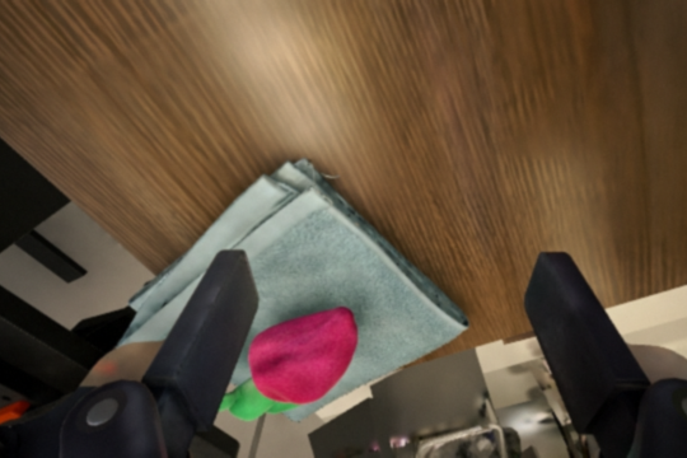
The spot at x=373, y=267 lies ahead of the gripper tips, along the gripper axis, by 0.074 m.
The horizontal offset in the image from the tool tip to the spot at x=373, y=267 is 0.009 m to the left.
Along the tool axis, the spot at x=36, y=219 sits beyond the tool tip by 0.182 m.
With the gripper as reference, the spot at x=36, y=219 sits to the left.
